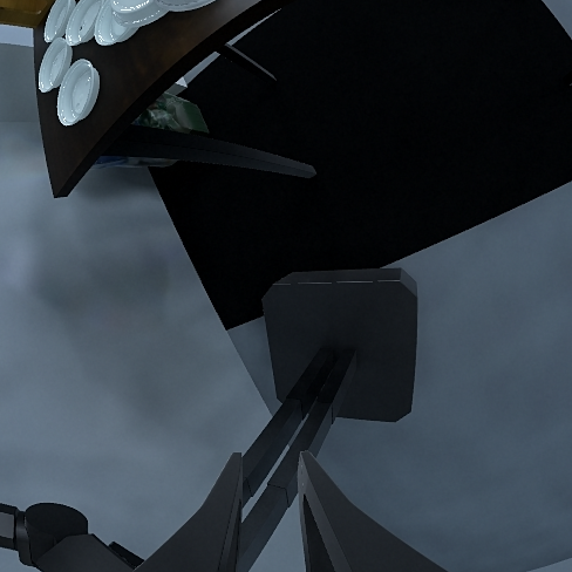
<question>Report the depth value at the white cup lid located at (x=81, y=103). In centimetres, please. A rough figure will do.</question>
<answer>28</answer>
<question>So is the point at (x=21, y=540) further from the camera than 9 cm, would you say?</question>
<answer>yes</answer>
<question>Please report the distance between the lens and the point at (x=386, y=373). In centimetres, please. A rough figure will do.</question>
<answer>110</answer>
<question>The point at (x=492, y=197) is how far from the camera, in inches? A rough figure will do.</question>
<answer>38</answer>
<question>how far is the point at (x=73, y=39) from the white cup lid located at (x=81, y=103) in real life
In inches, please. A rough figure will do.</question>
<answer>5</answer>
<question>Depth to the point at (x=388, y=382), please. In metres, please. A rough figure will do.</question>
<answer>1.10</answer>
